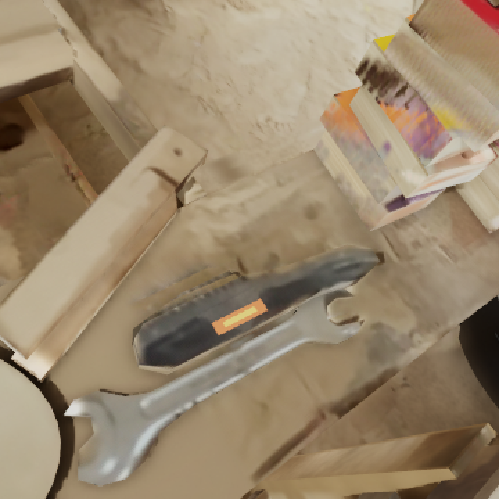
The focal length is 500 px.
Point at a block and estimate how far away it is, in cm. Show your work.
Position in the image: (343, 133)
Edge pixels: (336, 94), (380, 203)
Span in the image = √((380 - 336)² + (203 - 94)²) = 118 px
Real span ≈ 11.5 cm
Depth = focal length · real span / span in the image = 500 · 11.5 / 118 = 48.7 cm
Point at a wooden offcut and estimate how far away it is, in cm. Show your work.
Position in the image: (114, 211)
Edge pixels: (3, 342), (187, 138)
Span in the image = √((187 - 3)² + (342 - 138)²) = 275 px
Real span ≈ 25.2 cm
Depth = focal length · real span / span in the image = 500 · 25.2 / 275 = 45.8 cm
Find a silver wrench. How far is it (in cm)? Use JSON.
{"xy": [126, 440], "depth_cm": 38.2}
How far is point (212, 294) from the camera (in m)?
0.431
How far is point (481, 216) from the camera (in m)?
0.559
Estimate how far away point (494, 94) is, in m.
0.359
